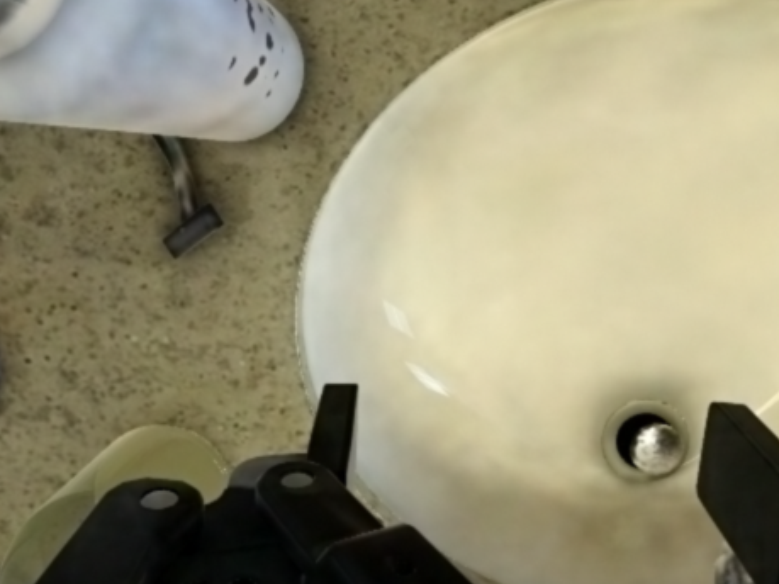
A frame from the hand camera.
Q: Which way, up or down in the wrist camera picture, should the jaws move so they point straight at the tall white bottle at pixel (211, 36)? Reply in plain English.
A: The answer is up.
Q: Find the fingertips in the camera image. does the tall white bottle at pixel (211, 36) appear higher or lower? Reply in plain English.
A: The tall white bottle at pixel (211, 36) is higher in the camera image.
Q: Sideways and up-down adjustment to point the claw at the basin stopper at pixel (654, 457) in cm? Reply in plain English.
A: Roughly 15.2 centimetres right and 19.3 centimetres down.
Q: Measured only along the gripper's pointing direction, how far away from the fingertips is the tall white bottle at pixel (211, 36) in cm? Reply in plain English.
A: Looks like 9.1 centimetres.
